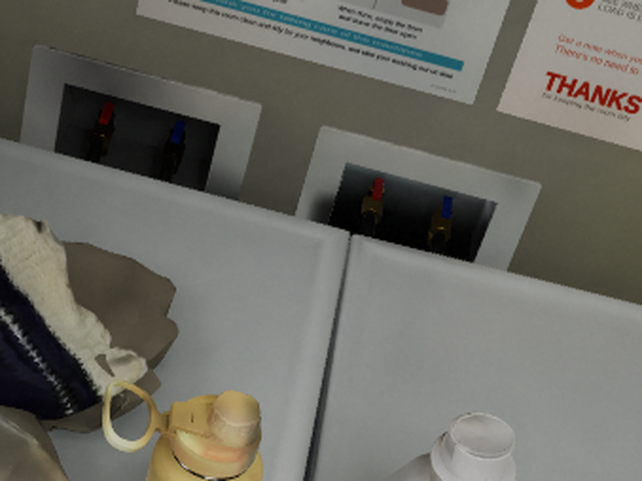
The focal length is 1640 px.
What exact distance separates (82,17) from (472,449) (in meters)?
0.868

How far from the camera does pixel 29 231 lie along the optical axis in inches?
61.41

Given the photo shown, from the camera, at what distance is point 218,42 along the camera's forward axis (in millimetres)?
1908

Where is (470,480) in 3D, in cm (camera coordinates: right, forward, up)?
(11.6, 126.4, -18.5)

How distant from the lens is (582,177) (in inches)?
77.32

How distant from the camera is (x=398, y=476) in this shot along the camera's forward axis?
134.2 centimetres

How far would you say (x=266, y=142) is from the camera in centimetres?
199.0

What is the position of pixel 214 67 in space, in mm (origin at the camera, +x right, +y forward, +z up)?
(-123, 1930, 202)

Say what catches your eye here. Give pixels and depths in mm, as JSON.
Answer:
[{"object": "navy blue cloth", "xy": [10, 292], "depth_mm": 1511}]

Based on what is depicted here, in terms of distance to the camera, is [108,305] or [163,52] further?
[163,52]

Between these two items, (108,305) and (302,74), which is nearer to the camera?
(108,305)

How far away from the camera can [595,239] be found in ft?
6.631

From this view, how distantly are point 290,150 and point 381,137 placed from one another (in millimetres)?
114

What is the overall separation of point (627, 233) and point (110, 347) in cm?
74.1

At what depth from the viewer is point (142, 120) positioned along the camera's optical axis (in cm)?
209.8

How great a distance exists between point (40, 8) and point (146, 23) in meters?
0.123

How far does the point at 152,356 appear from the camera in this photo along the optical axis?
1.597 metres
